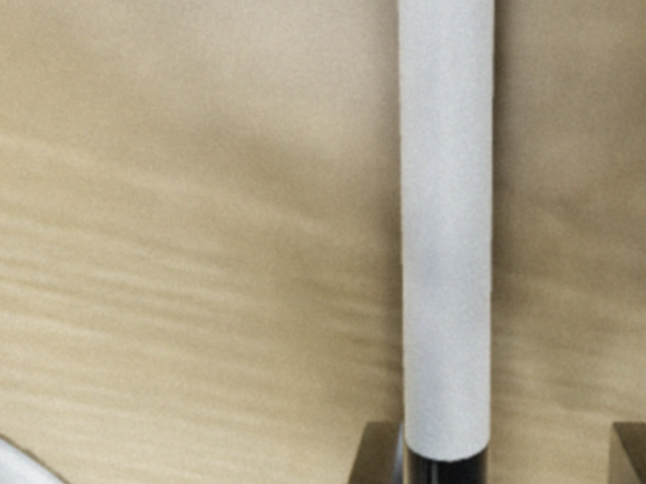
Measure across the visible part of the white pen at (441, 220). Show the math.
Actual span ≈ 1.6 cm
Edge pixels: (403, 220), (489, 220)
Span in the image = 489 - 403 = 86 px
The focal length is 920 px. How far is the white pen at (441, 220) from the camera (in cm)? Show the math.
Distance from the camera = focal length * actual span / span in the image = 920 * 1.6 / 86 = 17.1 cm
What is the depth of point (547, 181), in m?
0.181
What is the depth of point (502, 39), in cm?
16.8
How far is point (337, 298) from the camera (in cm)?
19.3
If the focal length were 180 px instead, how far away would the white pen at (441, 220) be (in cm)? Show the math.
Distance from the camera = focal length * actual span / span in the image = 180 * 1.6 / 86 = 3.3 cm
